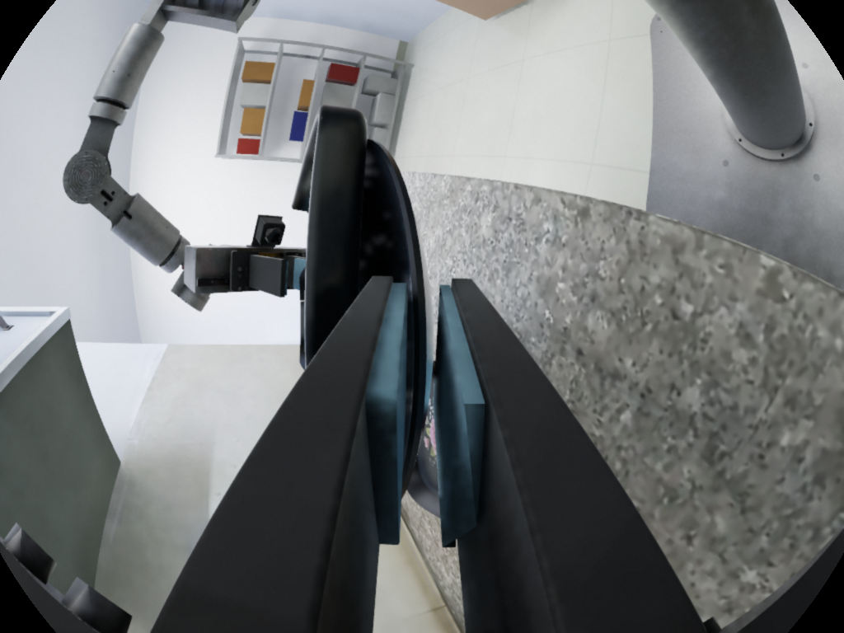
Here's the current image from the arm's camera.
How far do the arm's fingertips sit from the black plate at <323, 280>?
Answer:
3.5 cm
